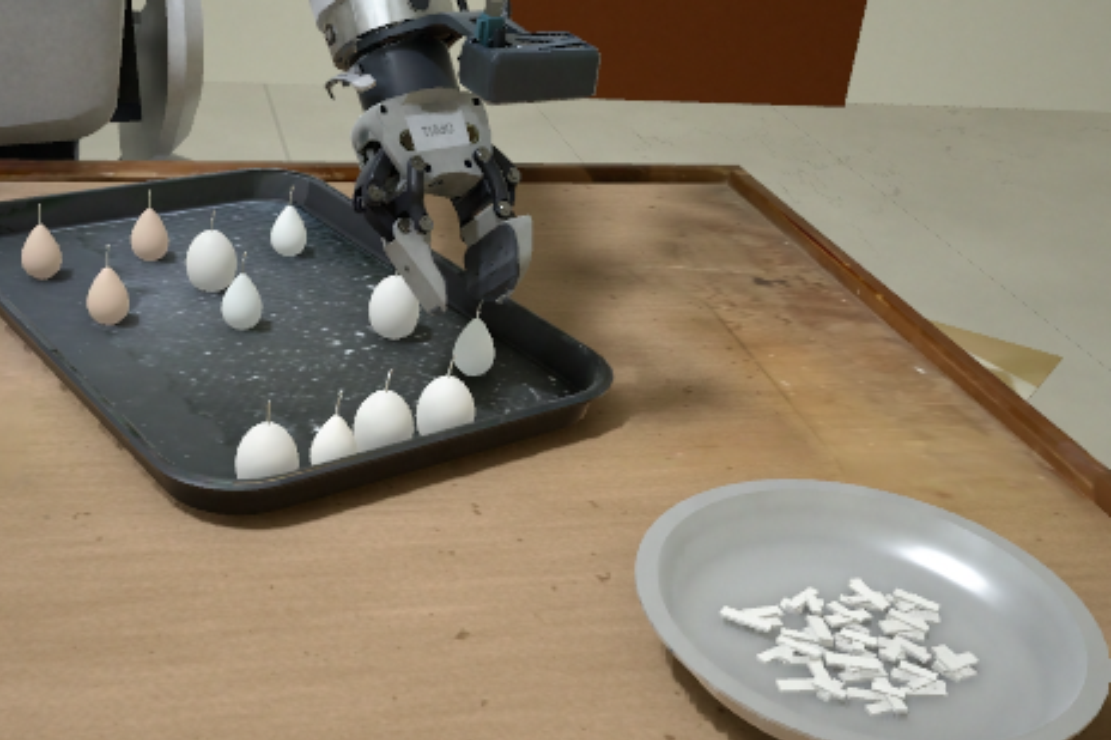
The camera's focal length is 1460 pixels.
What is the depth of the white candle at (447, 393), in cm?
78.8
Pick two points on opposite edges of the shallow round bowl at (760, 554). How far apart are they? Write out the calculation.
Real span ≈ 20.7 cm
Edge pixels: (637, 550), (1101, 705)
Span in pixels = √((1101 − 637)² + (705 − 550)²) = 489 px
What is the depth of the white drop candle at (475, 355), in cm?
88.9
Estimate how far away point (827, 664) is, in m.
0.653
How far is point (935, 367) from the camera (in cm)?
97.3
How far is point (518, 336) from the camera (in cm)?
92.8
